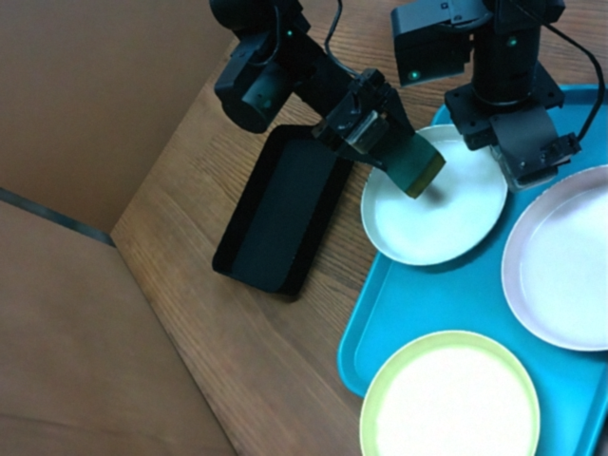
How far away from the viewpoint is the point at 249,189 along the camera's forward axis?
0.918m

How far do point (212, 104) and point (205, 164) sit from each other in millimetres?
165

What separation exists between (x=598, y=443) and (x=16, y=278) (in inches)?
30.59

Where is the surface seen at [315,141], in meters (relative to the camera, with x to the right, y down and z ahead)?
(0.019, -0.142, 0.896)

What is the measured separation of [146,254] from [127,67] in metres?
0.400

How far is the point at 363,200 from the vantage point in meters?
0.712

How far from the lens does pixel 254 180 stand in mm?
921

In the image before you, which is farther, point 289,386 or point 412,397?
point 289,386

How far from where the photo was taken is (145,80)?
120.1cm

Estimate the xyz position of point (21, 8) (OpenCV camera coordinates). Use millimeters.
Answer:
(-531, -413, 1031)

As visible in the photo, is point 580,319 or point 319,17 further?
point 319,17

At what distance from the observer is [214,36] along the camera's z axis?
48.90 inches

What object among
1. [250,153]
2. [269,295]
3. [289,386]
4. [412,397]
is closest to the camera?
[412,397]

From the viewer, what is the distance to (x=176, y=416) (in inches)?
29.28

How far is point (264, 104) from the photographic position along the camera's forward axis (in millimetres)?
567

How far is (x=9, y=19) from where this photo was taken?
3.376ft

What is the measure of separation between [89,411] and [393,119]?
49.7 centimetres
